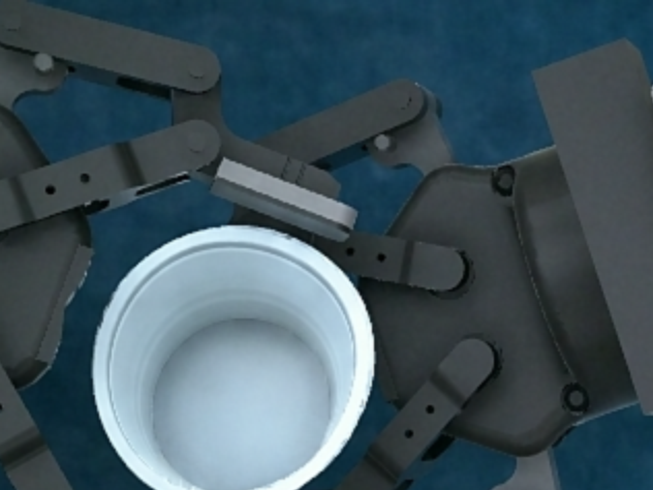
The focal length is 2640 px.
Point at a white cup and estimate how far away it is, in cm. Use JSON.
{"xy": [213, 342], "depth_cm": 76.4}
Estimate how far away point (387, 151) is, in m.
0.73
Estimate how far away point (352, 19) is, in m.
0.86
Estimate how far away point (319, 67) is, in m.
0.86
